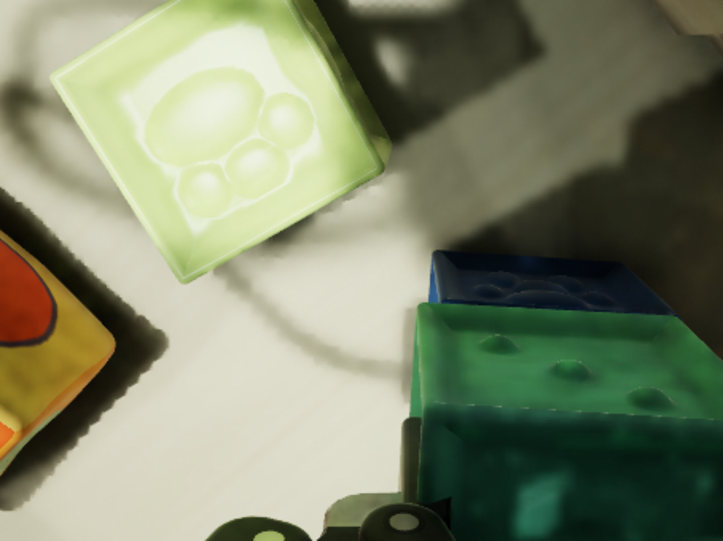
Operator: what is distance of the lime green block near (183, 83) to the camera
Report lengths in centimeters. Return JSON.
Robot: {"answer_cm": 18.9}
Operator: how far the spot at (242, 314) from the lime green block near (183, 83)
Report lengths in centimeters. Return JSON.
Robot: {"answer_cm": 8.2}
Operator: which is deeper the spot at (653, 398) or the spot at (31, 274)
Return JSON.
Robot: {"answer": "spot at (31, 274)"}
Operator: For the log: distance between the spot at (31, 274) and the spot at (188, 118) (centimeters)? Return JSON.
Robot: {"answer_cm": 7.6}
